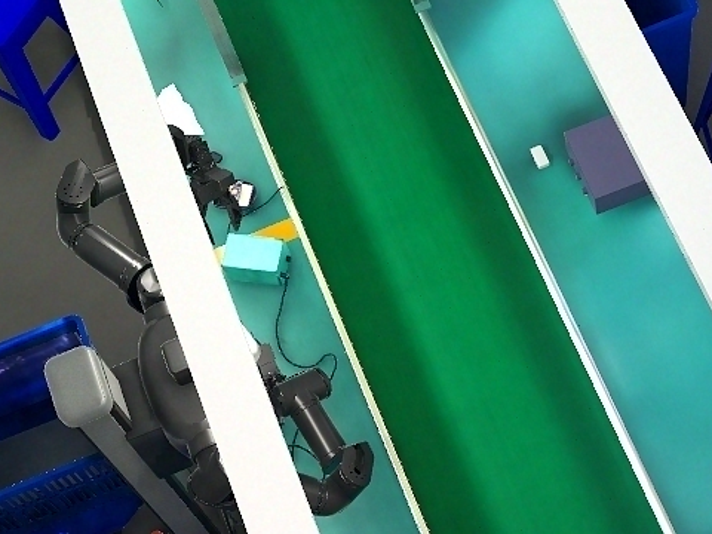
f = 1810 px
Need the farther of the point at 143,160 and the point at 568,327 from the camera. Answer in a sentence.
Answer:
The point at 568,327 lies farther out.
What distance separates the point at 610,328 from the camera? Tell me briefly.
Answer:
Looks like 4.45 metres.
Range to the teal power box at 245,260? Answer in a sentence.
Answer:
Its depth is about 4.59 metres.
At what distance from the camera does the point at 365,344 appear? Answer in a sentence.
Answer:
I'd say 4.55 metres.
